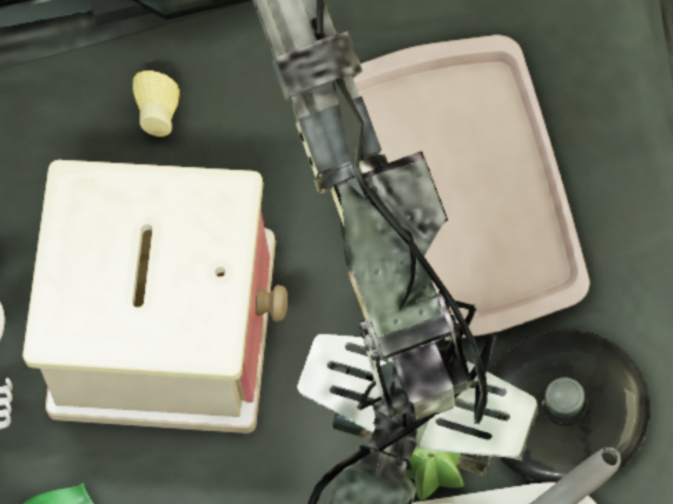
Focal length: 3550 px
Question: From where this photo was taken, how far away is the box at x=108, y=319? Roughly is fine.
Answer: about 2.4 meters

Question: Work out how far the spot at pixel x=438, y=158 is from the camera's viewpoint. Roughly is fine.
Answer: about 2.5 meters

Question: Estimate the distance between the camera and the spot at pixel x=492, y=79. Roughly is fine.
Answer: about 2.5 meters

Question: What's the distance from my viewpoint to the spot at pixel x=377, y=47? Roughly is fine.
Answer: about 2.6 meters

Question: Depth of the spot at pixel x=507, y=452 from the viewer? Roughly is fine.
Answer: about 2.3 meters

